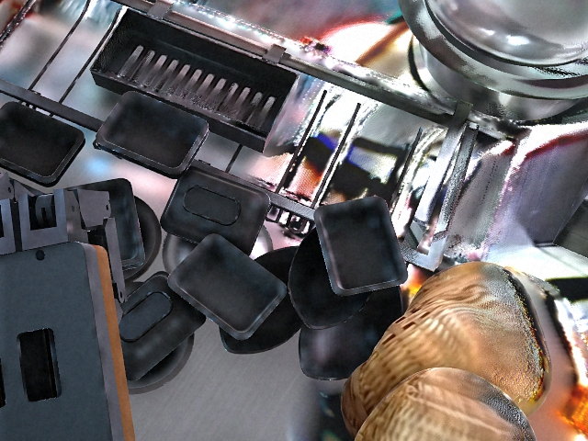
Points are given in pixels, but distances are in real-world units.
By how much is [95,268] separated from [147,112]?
0.42 meters

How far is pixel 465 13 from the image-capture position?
2.847 ft

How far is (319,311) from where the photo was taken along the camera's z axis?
773 mm

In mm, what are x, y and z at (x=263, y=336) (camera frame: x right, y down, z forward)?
(-28, 107, 789)

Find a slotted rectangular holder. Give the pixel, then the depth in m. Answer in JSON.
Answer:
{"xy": [155, 69], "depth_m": 0.925}

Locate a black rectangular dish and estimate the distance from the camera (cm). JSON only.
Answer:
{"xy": [369, 249], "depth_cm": 78.5}

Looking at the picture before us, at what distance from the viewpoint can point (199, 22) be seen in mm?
924

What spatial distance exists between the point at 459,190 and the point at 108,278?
46.8 centimetres

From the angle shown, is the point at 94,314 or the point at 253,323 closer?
the point at 94,314

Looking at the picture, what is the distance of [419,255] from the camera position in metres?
0.81

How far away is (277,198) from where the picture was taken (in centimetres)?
83.1

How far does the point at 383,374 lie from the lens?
72.6 centimetres

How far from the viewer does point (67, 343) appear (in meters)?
0.43

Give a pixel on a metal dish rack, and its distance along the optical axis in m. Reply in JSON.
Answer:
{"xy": [414, 258], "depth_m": 0.809}

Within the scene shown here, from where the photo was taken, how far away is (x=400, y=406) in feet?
2.24

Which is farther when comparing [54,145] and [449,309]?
[54,145]

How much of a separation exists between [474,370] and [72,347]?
0.39 m

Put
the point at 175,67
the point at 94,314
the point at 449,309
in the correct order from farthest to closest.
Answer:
the point at 175,67
the point at 449,309
the point at 94,314

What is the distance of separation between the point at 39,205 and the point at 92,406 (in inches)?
4.19

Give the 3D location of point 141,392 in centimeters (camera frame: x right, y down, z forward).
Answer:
(-13.3, 15.0, 74.8)
